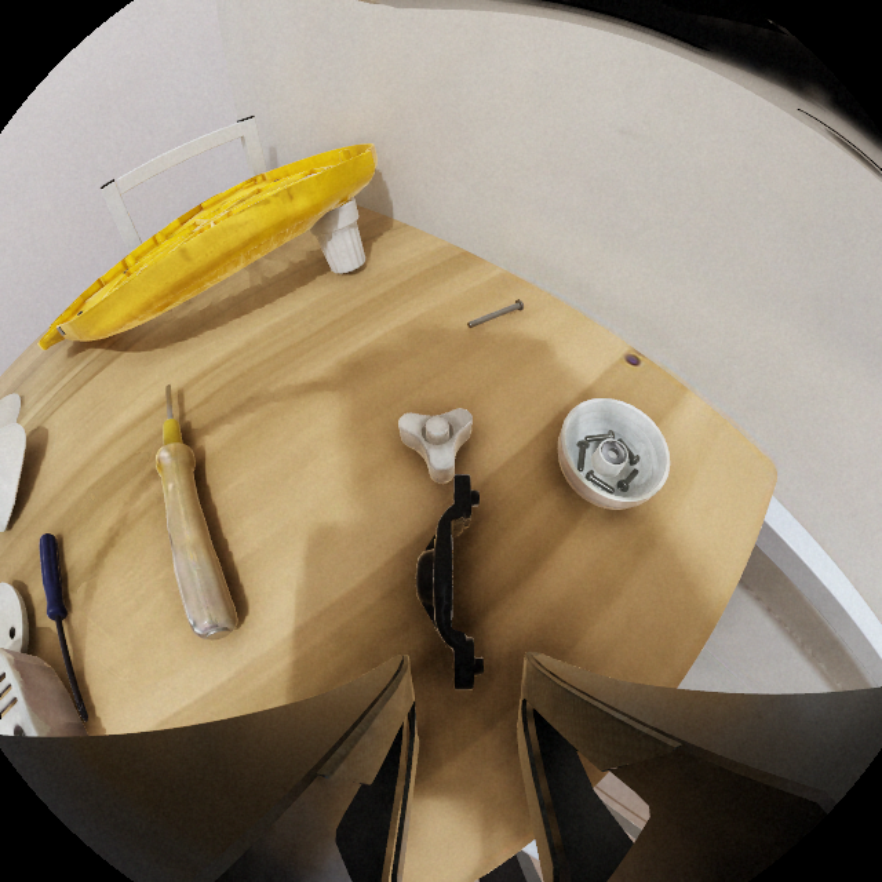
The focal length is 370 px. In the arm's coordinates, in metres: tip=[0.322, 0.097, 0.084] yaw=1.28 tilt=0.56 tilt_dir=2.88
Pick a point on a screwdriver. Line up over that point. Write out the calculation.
Screwdriver: at (211, 596)
Going straight down, the gripper lands at: (462, 677)
Gap right in the picture ≈ -0.069 m
Gap up in the picture ≈ 0.016 m
Picture right, in the arm's axes = (cos(yaw), sin(yaw)) = (cos(1.28), sin(1.28)) = (0.287, 0.958)
Picture up, in the arm's axes = (-sin(yaw), cos(yaw)) = (-0.958, 0.287)
Move = gap right × picture right + gap up × picture up = -0.069 × (0.287, 0.958) + 0.016 × (-0.958, 0.287) = (-0.035, -0.062) m
Target = tip + move = (0.322, 0.097) + (-0.035, -0.062) = (0.287, 0.035) m
Distance to move = √((-0.035)² + (-0.062)²) = 0.071 m
Lined up already (within 0.02 m)? 0.071 ≥ 0.02, so no
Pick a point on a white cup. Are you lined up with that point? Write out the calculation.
White cup: at (605, 459)
Going straight down, the gripper lands at: (462, 677)
Gap right in the picture ≈ 0.048 m
Gap up in the picture ≈ 0.062 m
Picture right, in the arm's axes = (cos(yaw), sin(yaw)) = (cos(1.28), sin(1.28)) = (0.287, 0.958)
Picture up, in the arm's axes = (-sin(yaw), cos(yaw)) = (-0.958, 0.287)
Move = gap right × picture right + gap up × picture up = 0.048 × (0.287, 0.958) + 0.062 × (-0.958, 0.287) = (-0.046, 0.064) m
Target = tip + move = (0.322, 0.097) + (-0.046, 0.064) = (0.276, 0.161) m
Distance to move = √((-0.046)² + 0.064²) = 0.079 m
Lined up (within 0.02 m)? 0.079 ≥ 0.02, so no
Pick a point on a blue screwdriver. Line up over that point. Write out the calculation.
Blue screwdriver: at (53, 597)
Going straight down, the gripper lands at: (462, 677)
Gap right in the picture ≈ -0.161 m
Gap up in the picture ≈ -0.003 m
Picture right, in the arm's axes = (cos(yaw), sin(yaw)) = (cos(1.28), sin(1.28)) = (0.287, 0.958)
Picture up, in the arm's axes = (-sin(yaw), cos(yaw)) = (-0.958, 0.287)
Move = gap right × picture right + gap up × picture up = -0.161 × (0.287, 0.958) + (-0.003) × (-0.958, 0.287) = (-0.043, -0.155) m
Target = tip + move = (0.322, 0.097) + (-0.043, -0.155) = (0.279, -0.058) m
Distance to move = √((-0.043)² + (-0.155)²) = 0.161 m
Lined up already (within 0.02 m)? 0.161 ≥ 0.02, so no
